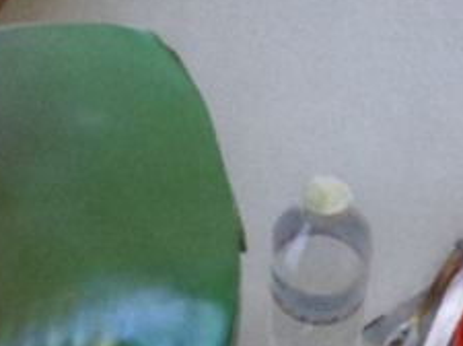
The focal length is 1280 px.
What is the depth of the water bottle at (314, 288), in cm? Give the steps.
True size: about 6.2 cm
Opposite edges: (268, 288), (367, 288)
Size in pixels = 367 - 268 = 99 px
Distance = focal length * true size / size in pixels = 1280 * 6.2 / 99 = 80.2 cm
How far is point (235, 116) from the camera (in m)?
0.995
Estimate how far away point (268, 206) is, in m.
0.950
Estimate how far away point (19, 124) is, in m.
0.694
